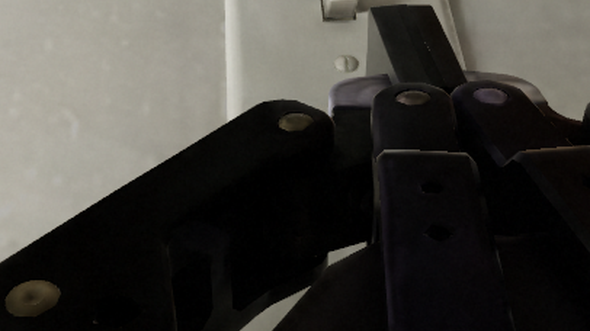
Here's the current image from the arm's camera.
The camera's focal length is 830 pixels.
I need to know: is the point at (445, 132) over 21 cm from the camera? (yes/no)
no
